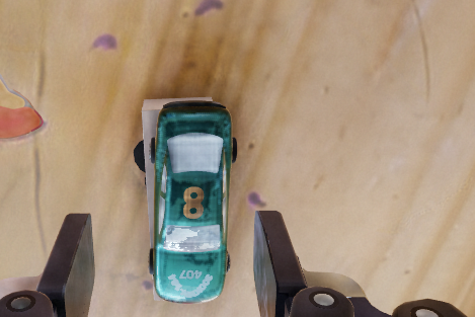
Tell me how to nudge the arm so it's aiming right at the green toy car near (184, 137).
right by 0.002 m, up by 0.021 m

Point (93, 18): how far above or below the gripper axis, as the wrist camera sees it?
up by 0.055 m

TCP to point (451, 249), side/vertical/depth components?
right by 0.109 m, down by 0.036 m, forward by 0.056 m

